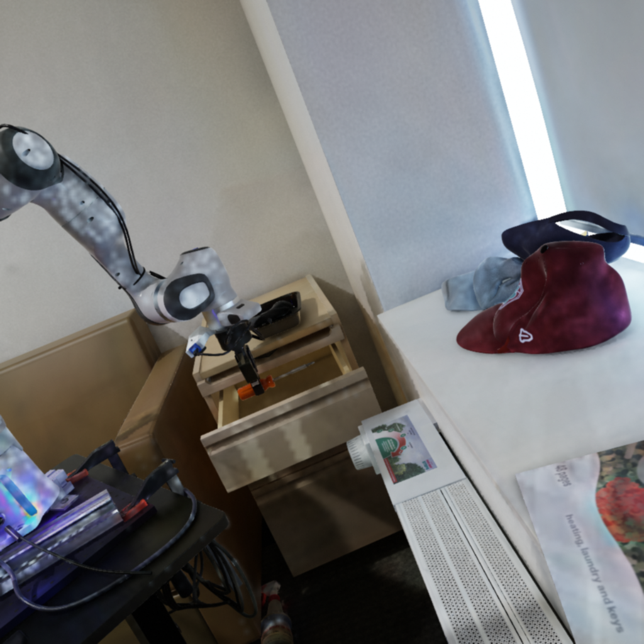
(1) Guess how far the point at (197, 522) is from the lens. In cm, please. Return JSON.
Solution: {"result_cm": 83.1}
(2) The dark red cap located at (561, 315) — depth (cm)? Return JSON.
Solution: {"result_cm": 79.7}
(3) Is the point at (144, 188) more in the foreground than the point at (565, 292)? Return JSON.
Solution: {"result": false}
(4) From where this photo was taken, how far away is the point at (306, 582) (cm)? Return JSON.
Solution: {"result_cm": 174.3}
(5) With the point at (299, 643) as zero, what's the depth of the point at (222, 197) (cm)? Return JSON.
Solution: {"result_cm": 36.1}
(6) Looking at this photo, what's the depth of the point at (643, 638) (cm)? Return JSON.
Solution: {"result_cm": 40.7}
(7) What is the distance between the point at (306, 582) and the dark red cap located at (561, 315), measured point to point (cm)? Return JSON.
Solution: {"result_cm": 127.5}
